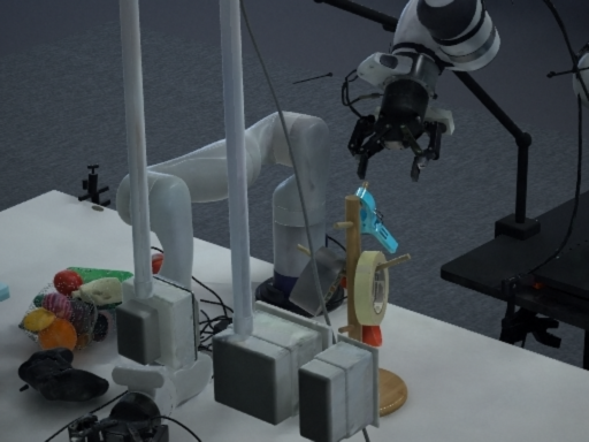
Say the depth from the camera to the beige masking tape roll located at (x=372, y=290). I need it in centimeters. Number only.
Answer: 277
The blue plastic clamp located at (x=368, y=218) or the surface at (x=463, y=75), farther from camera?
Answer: surface at (x=463, y=75)
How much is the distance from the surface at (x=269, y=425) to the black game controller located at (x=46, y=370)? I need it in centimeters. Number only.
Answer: 38
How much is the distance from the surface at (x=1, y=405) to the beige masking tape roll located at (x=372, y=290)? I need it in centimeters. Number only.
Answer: 64
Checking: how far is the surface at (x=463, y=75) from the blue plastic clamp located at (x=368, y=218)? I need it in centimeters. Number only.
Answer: 55
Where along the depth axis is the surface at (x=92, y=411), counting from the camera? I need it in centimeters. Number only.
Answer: 286
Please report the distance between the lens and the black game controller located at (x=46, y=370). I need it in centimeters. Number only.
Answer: 290
